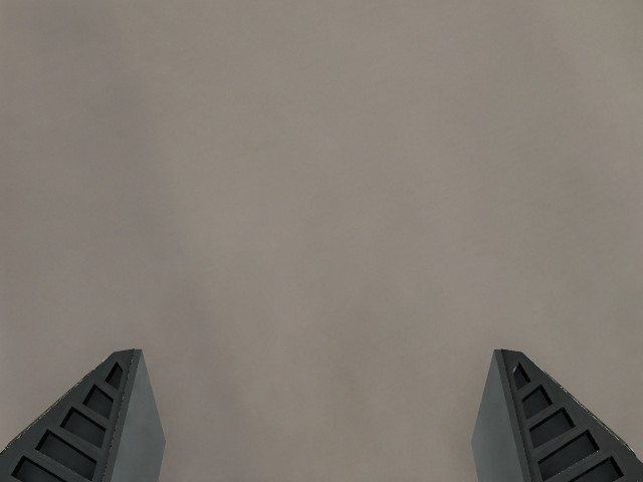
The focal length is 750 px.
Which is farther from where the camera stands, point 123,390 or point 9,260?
point 9,260

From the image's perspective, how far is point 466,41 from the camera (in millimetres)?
212

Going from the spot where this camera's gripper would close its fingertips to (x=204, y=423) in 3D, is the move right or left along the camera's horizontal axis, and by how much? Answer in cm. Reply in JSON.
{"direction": "left", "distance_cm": 3.0}

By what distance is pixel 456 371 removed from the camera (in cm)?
19.8

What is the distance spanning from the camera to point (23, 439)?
0.351ft

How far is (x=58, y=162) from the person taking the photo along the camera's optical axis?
0.211 m

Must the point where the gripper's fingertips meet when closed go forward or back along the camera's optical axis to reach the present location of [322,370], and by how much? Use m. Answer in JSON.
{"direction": "forward", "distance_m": 0.068}

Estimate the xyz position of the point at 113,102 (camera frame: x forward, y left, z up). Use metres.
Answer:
(0.213, 0.059, 0.039)

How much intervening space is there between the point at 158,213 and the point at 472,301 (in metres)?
0.089

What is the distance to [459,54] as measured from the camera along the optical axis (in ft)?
0.694

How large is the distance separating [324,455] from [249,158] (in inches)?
3.27

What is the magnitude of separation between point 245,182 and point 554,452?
124 mm

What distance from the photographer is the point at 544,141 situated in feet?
0.678

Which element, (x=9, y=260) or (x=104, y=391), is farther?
(x=9, y=260)

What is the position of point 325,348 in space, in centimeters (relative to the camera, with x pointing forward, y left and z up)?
(20.0, -0.1, -2.9)

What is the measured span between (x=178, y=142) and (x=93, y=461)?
121mm

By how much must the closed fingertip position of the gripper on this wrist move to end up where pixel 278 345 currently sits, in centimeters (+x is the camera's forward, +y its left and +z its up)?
(7.0, 1.1, -0.4)

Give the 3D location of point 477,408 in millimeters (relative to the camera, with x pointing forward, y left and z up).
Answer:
(196, -41, -44)

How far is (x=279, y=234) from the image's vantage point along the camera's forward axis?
0.205 metres

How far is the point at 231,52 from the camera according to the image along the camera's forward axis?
21.4 centimetres

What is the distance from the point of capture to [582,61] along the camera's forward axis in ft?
0.689

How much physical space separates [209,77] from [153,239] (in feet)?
0.160

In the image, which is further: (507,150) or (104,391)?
(507,150)

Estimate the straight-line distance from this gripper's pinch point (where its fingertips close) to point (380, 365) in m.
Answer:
0.071

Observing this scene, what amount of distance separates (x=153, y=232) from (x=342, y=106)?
6.3cm
